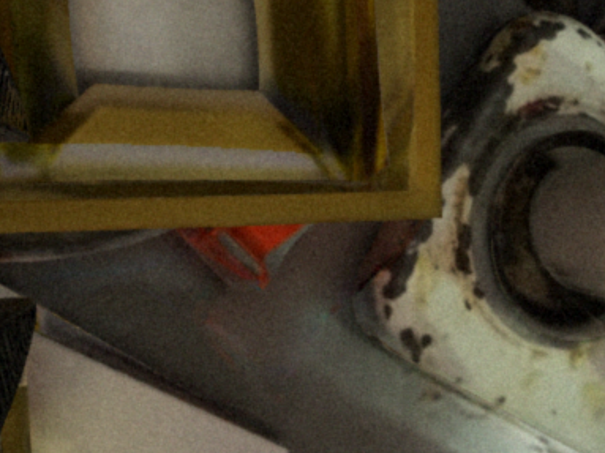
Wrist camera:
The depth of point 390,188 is 26.2 centimeters.
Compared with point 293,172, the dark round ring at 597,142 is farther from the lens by 18.4 centimeters.
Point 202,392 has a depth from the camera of 40.1 centimeters.
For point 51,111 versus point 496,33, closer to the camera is point 51,111.
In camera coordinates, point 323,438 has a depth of 42.8 centimeters.
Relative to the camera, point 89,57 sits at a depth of 26.0 centimeters.
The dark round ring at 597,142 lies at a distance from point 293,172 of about 25.8 centimeters.
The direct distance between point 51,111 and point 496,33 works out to 29.7 centimeters.
